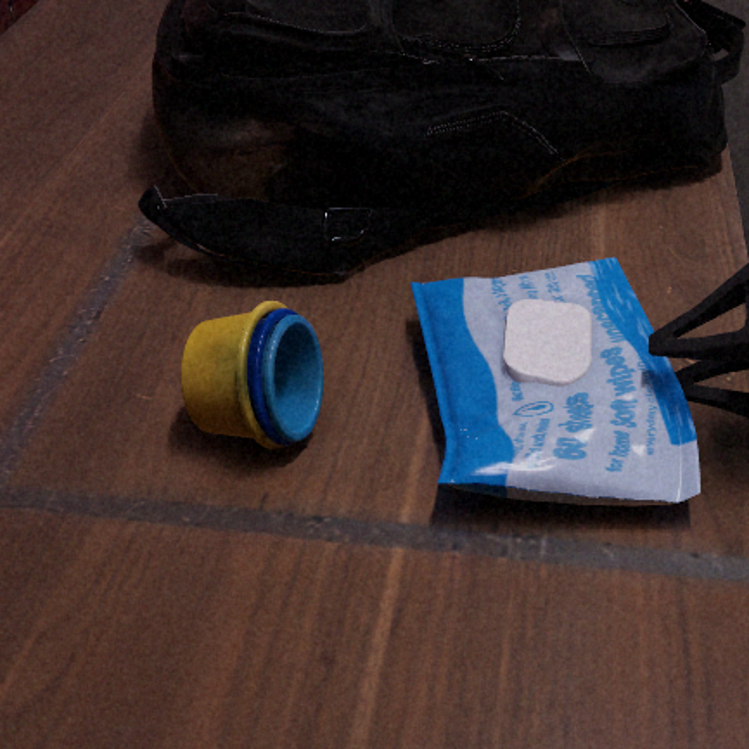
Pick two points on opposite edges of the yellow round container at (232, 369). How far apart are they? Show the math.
True size: about 7.1 cm
Endpoints: (230, 435), (235, 314)
Apparent size = sqrt((235 - 230)^2 + (435 - 314)^2) = 121 px
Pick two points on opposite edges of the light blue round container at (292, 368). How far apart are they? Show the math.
True size: about 7.3 cm
Endpoints: (292, 315), (292, 440)
Apparent size = 440 - 315 = 125 px
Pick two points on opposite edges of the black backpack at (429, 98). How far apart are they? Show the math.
True size: about 45.4 cm
Endpoints: (156, 45), (717, 155)
Apparent size = sqrt((717 - 156)^2 + (155 - 45)^2) = 572 px
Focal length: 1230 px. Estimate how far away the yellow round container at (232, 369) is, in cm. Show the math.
Distance = focal length * true size / apparent size = 1230 * 7.1 / 121 = 72.2 cm
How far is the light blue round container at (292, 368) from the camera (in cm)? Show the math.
Distance = focal length * true size / apparent size = 1230 * 7.3 / 125 = 71.8 cm
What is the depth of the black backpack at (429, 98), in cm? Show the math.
Distance = focal length * true size / apparent size = 1230 * 45.4 / 572 = 97.6 cm
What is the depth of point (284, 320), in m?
0.713
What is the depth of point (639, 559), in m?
0.667
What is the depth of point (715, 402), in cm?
71.4
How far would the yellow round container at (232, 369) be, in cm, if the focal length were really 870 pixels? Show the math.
Distance = focal length * true size / apparent size = 870 * 7.1 / 121 = 51.0 cm
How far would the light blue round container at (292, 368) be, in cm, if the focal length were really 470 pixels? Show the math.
Distance = focal length * true size / apparent size = 470 * 7.3 / 125 = 27.4 cm
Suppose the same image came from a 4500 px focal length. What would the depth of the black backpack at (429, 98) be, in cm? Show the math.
Distance = focal length * true size / apparent size = 4500 * 45.4 / 572 = 357.2 cm
